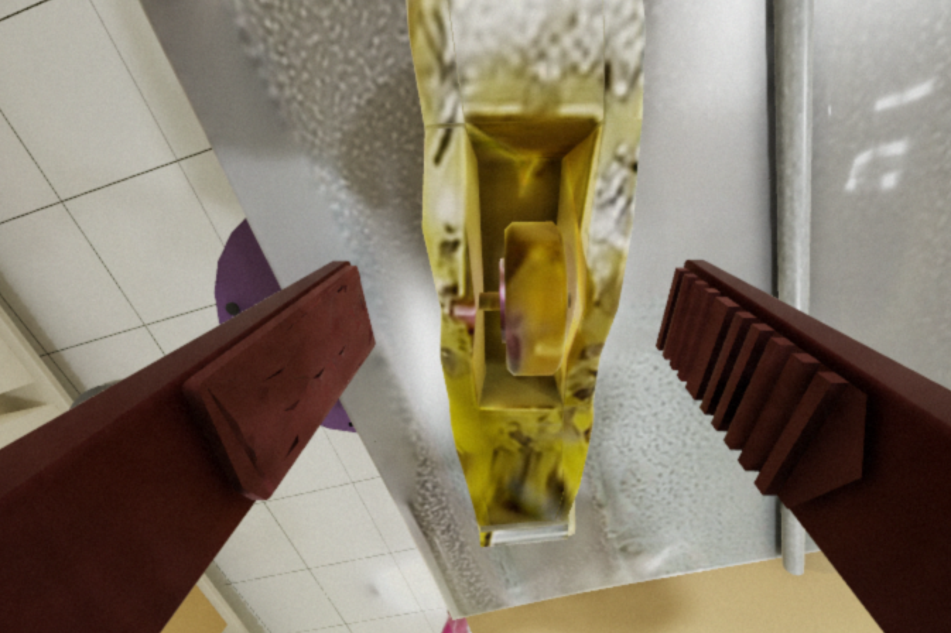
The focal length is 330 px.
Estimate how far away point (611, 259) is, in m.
0.084
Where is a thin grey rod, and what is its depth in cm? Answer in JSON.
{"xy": [789, 16], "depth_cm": 10.4}
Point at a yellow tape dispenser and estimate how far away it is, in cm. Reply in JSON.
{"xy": [564, 82], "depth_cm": 6.8}
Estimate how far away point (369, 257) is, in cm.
14.0
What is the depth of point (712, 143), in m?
0.124
